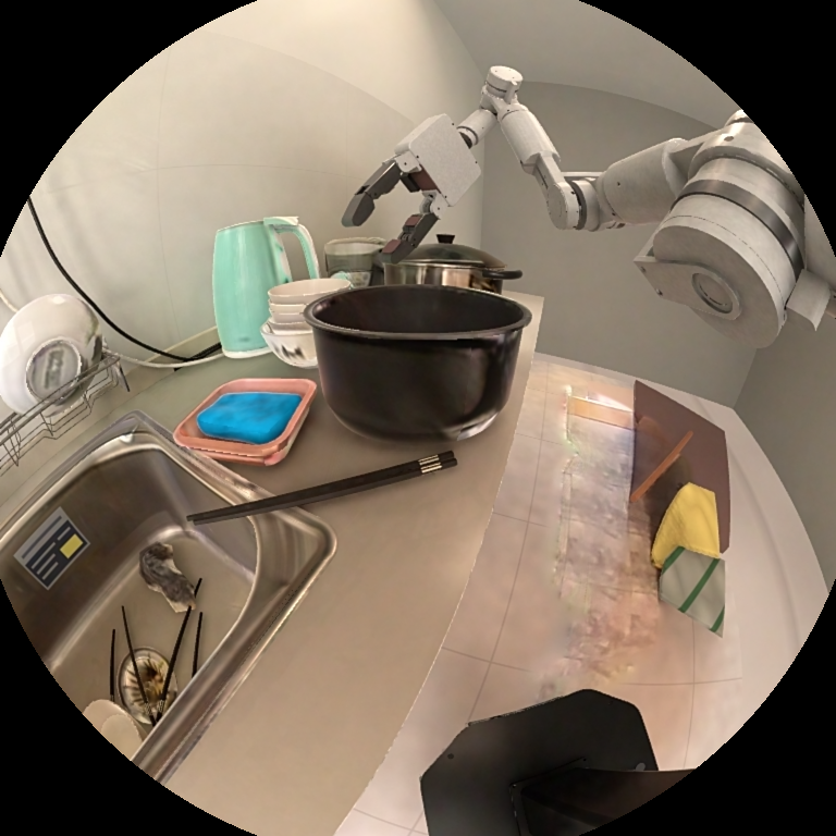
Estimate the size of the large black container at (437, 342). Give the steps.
Real span ~ 18.2 cm
Edges: (317, 365), (515, 365)
Apparent span = 515 - 317 = 198 px
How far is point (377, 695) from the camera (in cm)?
11.7
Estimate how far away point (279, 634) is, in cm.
14.1
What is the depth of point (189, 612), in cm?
28.4
